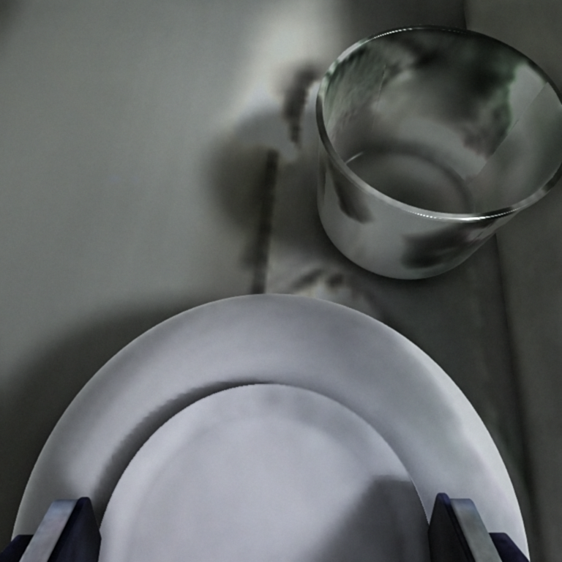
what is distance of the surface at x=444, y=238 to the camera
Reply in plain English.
Around 173 millimetres.
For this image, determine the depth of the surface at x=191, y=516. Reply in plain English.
Maybe 92 millimetres.
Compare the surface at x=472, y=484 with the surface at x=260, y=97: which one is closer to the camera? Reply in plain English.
The surface at x=472, y=484 is in front.
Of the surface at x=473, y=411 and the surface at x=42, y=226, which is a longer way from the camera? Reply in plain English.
The surface at x=42, y=226, by depth.
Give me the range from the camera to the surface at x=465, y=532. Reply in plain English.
The depth is 76 millimetres.
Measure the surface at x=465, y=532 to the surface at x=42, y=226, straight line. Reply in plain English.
Just about 253 millimetres.
